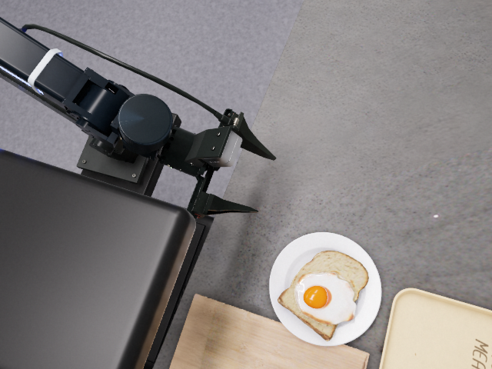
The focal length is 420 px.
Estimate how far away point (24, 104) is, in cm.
191.3
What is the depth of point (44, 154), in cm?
182.8
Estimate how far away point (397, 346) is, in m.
0.74
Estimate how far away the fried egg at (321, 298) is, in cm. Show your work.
True span ≈ 10.2 cm
Edge pixels: (295, 300), (353, 296)
Span in pixels = √((353 - 295)² + (300 - 296)²) = 58 px
Distance from the camera = focal length × true span / span in pixels = 420 × 10.2 / 58 = 73.9 cm
